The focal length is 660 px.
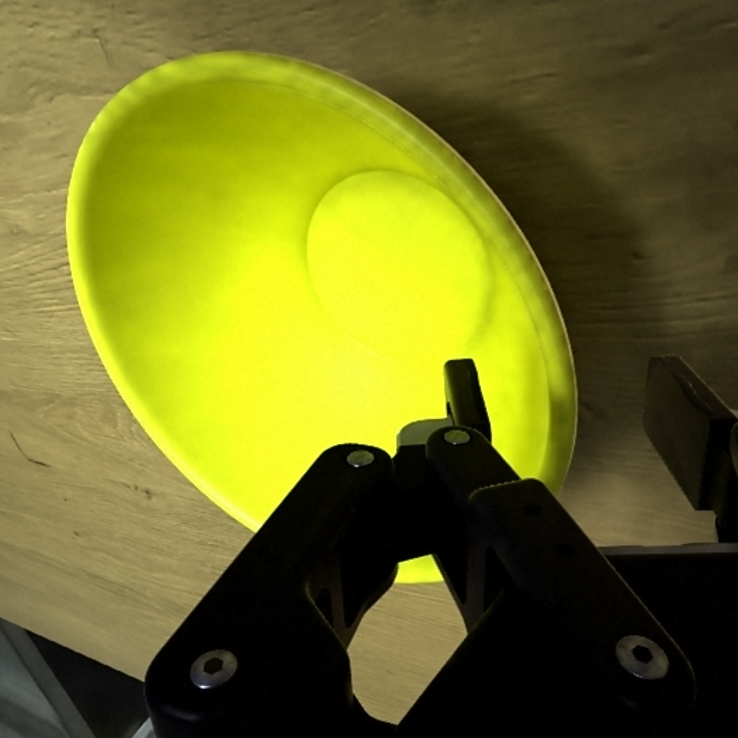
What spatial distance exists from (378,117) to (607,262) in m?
0.103

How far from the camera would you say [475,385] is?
14.7 cm

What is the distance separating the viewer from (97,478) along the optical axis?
463 millimetres

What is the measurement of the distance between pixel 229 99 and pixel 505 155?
8.5 centimetres

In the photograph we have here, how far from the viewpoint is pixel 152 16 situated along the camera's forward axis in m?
0.246

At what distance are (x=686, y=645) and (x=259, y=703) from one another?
5.1 cm

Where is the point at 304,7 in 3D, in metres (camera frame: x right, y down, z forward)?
(-0.021, -0.118, 0.214)

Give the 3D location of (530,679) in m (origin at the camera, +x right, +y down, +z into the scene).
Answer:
(0.019, 0.036, 0.076)

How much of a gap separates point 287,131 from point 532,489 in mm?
150

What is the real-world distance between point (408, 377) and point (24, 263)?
0.241 m

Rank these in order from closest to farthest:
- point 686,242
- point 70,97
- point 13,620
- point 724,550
point 724,550 → point 686,242 → point 70,97 → point 13,620

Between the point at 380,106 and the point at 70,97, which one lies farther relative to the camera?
the point at 70,97

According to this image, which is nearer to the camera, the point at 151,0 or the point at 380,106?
the point at 380,106

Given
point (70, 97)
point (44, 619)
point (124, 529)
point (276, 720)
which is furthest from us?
point (44, 619)

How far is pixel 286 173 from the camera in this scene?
0.756 feet

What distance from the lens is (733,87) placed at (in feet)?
0.545

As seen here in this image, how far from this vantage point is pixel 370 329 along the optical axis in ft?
0.871

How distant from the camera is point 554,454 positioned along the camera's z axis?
0.160 m

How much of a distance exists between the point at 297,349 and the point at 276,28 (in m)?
0.118

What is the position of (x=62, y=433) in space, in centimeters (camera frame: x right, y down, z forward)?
(-20.6, 4.3, 45.4)

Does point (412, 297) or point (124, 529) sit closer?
point (412, 297)

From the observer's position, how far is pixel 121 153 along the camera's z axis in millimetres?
193

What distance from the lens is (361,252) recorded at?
0.814 feet
